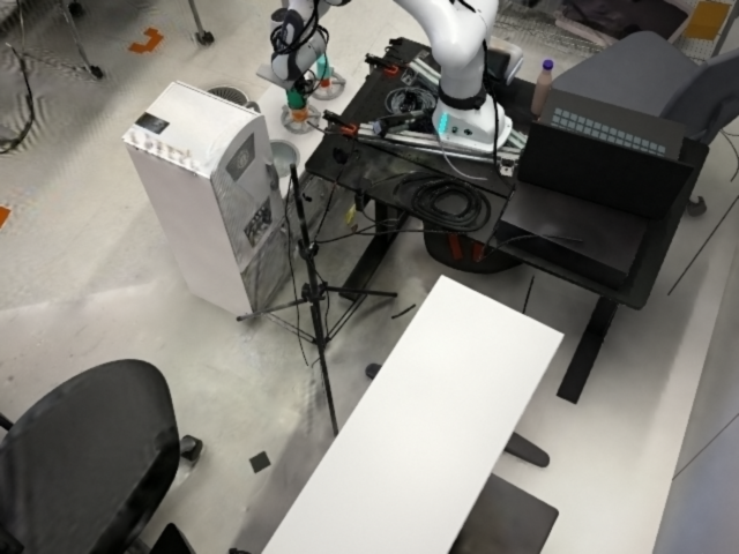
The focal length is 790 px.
1. I'd like the distance from the camera to the surface at (610, 162). Answer in metres. No need to be exact. Format: JSON
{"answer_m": 1.9}
2. I'd like the distance from the camera to the black electronic equipment located at (648, 182). Answer in metres. No need to be exact. Format: JSON
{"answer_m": 1.9}
3. I'd like the distance from the camera to the black case located at (602, 230). Answer in metres. No need to be exact. Format: JSON
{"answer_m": 2.0}
4. I'd like the distance from the camera to the toy fridge located at (252, 216). Answer in metres. No need to be exact. Format: JSON
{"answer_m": 2.4}
5. I'd like the distance from the camera to the surface at (321, 471). Answer in metres. No need to be exact. Format: JSON
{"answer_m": 1.7}
6. I'd like the distance from the camera to the surface at (231, 185). Answer in metres. No need to be exact. Format: JSON
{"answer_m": 2.2}
7. Need depth of the surface at (409, 523) from the camera. Answer in metres. No need to be exact. Format: JSON
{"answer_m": 1.6}
